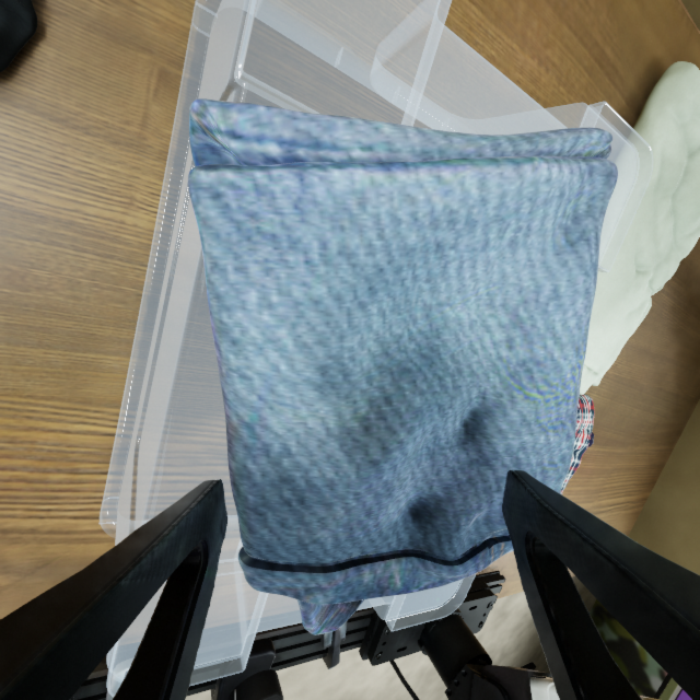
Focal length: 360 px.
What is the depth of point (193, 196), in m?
0.107
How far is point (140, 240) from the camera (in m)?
0.235
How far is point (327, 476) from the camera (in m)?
0.140
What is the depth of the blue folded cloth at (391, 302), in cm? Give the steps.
Physical size ≈ 20.1 cm
Endpoints: (369, 598), (405, 124)
Size in pixels = √((405 − 369)² + (598 − 124)²) = 475 px
Depth = focal length × physical size ÷ size in pixels = 360 × 20.1 ÷ 475 = 15.2 cm
